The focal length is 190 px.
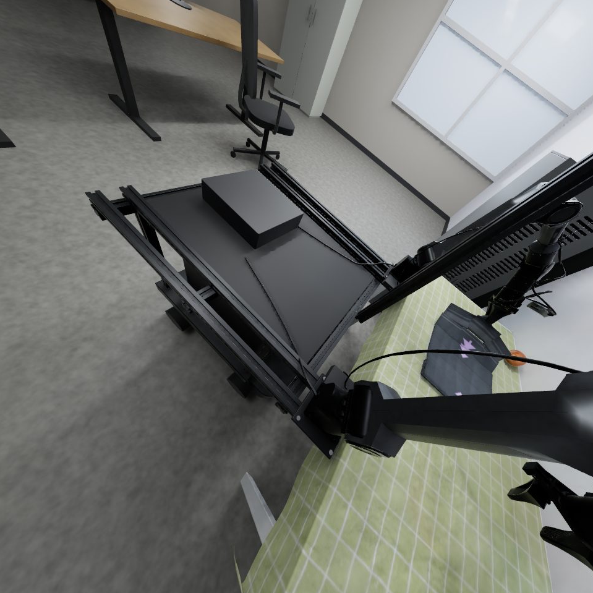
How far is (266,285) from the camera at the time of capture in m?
0.57

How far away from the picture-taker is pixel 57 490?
728mm

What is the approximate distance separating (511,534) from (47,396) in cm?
160.5

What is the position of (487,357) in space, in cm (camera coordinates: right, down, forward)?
(73.8, 23.3, 70.2)

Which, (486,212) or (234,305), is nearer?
(234,305)

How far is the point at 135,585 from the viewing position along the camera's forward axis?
0.69 m

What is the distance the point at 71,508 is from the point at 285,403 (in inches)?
38.73

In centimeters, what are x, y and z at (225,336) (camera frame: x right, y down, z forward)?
(-16.2, 8.9, 44.3)

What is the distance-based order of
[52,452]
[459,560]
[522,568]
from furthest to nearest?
[52,452]
[522,568]
[459,560]

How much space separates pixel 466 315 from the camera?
713 mm

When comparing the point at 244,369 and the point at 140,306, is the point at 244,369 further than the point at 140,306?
No

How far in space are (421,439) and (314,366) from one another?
304 mm

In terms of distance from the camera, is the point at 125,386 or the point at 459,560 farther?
the point at 125,386

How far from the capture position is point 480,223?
51.3cm

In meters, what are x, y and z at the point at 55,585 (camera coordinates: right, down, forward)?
(-0.760, 0.913, 0.643)

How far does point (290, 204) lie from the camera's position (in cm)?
69.5

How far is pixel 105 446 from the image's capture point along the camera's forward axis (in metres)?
0.81

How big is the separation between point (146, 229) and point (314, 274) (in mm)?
577

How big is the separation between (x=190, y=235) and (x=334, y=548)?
764 millimetres

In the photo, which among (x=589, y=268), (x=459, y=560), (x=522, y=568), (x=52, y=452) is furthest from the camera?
(x=589, y=268)

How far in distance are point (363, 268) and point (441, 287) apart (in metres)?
0.43

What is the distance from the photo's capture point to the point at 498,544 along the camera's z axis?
0.43 m

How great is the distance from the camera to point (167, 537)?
2.471 feet
